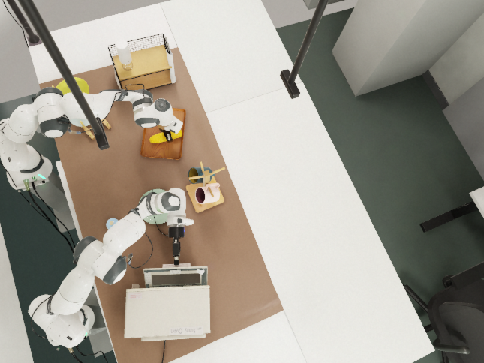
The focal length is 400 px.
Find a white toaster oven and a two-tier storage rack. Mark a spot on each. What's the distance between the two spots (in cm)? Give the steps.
White toaster oven: pixel (172, 318), depth ≈ 169.5 cm
Two-tier storage rack: pixel (151, 70), depth ≈ 212.3 cm
Offset across the image ≈ 118.3 cm
Depth offset = 212.3 - 169.5 = 42.8 cm
Straight-line distance = √(offset across the image² + depth offset²) = √(118.3² + 42.8²) = 125.8 cm
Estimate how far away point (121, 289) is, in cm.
189.9
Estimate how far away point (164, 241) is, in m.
1.997
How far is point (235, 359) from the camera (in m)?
1.862
